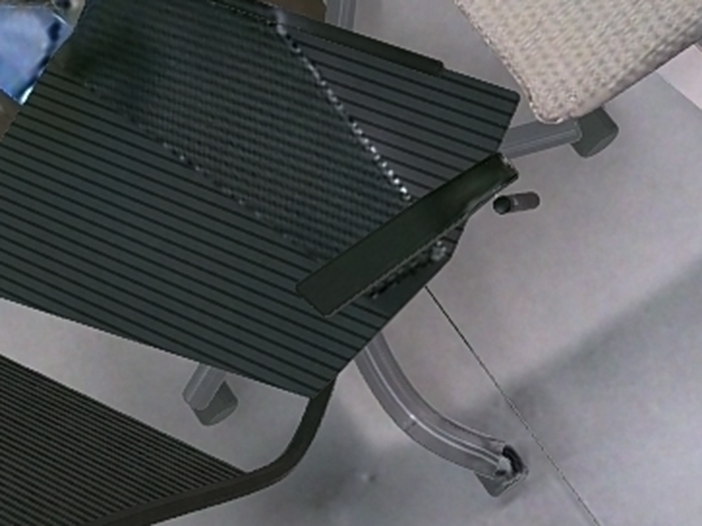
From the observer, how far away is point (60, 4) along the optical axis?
1.99 meters

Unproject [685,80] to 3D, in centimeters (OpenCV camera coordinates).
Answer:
(30.7, -16.9, 163.2)

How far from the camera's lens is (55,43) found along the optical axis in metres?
1.98

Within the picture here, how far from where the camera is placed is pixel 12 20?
6.563ft

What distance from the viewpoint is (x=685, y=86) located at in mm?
1649

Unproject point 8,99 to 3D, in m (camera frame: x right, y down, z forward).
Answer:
(-0.413, -0.197, 2.078)

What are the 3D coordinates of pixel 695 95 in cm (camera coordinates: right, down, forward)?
(32.8, -16.1, 169.9)

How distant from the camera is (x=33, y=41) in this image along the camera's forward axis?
78.26 inches

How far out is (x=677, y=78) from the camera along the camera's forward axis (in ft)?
5.28

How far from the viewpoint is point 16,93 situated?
78.40 inches

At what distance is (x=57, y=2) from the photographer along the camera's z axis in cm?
198.8

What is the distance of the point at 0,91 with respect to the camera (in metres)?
2.07
